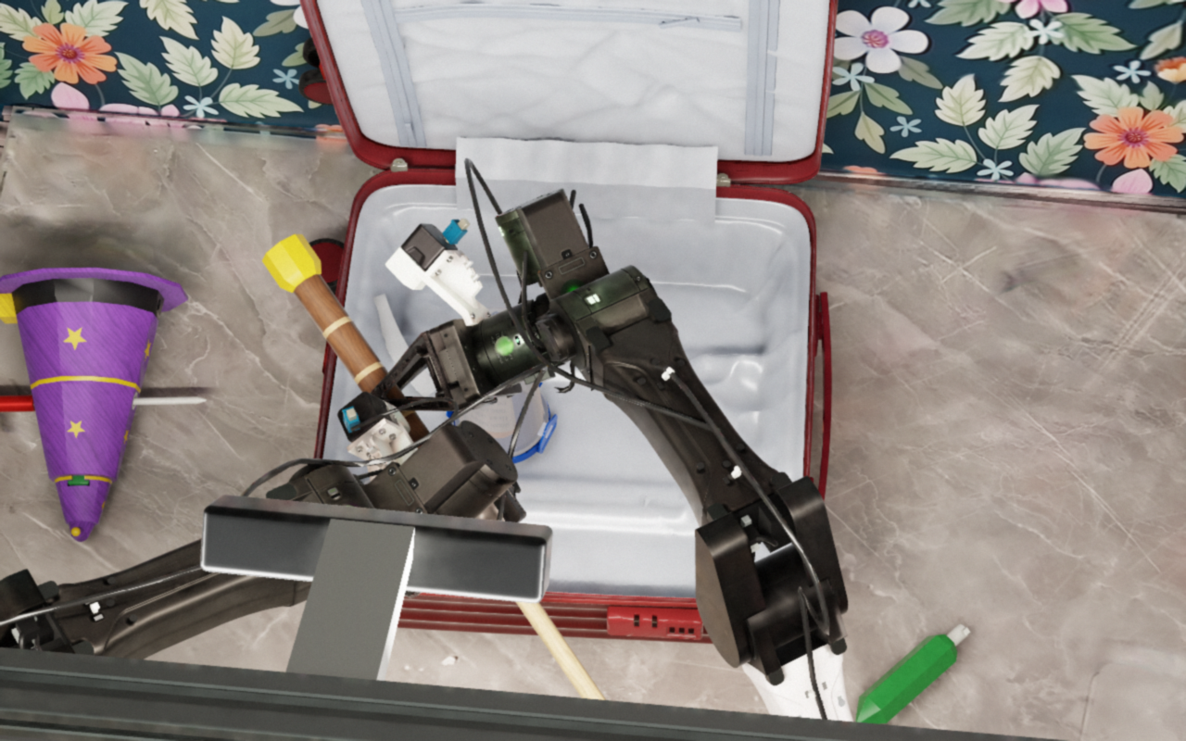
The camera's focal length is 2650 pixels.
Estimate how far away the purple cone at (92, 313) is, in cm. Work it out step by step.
True size ≈ 9.4 cm
Opposite edges: (90, 376), (94, 267)
Size in pixels = √((94 − 90)² + (376 − 267)²) = 109 px
Depth = focal length × true size ÷ size in pixels = 2650 × 9.4 ÷ 109 = 228.5 cm
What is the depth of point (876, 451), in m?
2.33
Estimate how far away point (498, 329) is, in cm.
204.9
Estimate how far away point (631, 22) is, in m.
2.11
